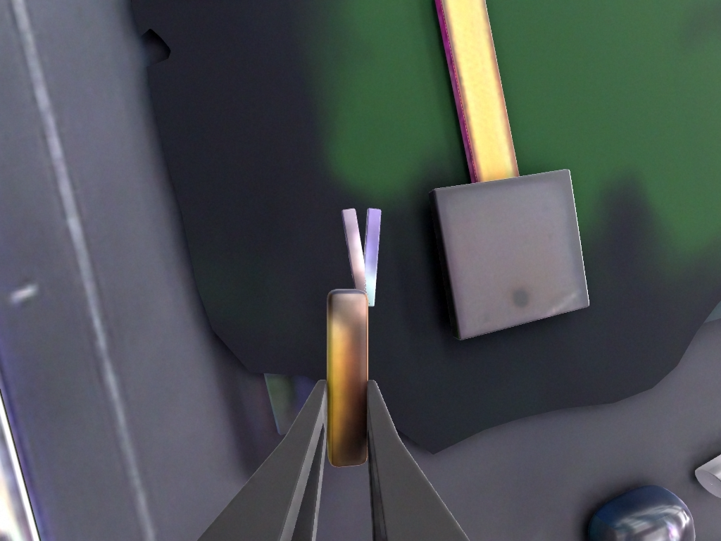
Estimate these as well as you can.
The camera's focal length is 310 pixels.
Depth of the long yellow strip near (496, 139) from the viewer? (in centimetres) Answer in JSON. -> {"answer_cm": 20.8}
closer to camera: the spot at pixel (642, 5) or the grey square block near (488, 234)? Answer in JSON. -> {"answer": "grey square block near (488, 234)"}
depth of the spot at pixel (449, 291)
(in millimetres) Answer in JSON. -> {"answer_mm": 194}
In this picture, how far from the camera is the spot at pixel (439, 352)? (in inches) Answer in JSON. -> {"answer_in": 8.2}
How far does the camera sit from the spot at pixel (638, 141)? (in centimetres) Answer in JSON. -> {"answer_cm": 24.0}
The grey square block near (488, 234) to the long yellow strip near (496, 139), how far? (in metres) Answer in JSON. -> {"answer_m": 0.067}
